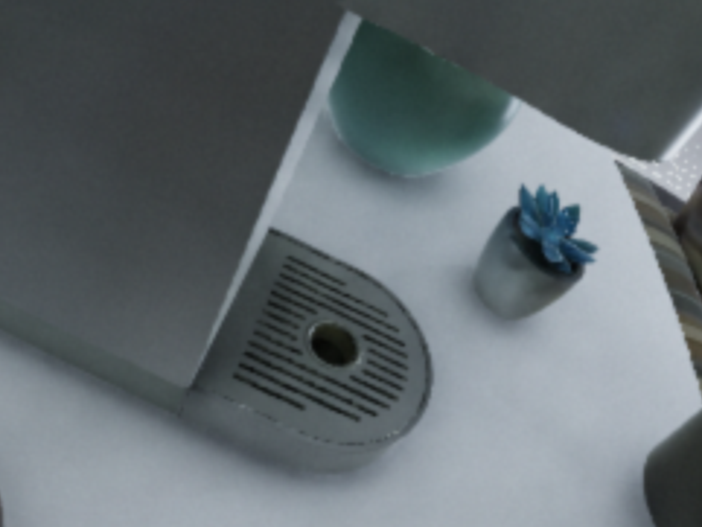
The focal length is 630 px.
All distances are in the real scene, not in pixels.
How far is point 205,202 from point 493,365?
0.24 metres

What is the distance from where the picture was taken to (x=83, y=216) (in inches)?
7.55

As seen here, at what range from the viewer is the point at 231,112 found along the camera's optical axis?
0.512ft

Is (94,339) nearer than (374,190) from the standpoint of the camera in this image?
Yes

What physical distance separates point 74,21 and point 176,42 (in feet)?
0.10

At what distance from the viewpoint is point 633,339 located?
45.1 cm

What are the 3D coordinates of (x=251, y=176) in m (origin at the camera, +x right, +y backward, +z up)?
(-0.026, -0.168, 0.024)

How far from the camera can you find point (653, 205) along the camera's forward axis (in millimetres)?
742

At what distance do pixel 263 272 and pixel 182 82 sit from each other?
0.509 ft

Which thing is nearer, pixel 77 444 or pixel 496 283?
pixel 77 444

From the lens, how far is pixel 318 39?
139 millimetres

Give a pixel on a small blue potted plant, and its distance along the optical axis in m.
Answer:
(505, 266), 0.369 m

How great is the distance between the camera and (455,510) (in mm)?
291

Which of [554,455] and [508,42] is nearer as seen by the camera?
[508,42]

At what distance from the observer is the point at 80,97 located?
161 millimetres

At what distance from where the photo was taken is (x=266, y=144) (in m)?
0.16

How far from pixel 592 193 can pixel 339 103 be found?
0.29 m

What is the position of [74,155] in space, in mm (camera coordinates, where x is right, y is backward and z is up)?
(-81, -175, 34)
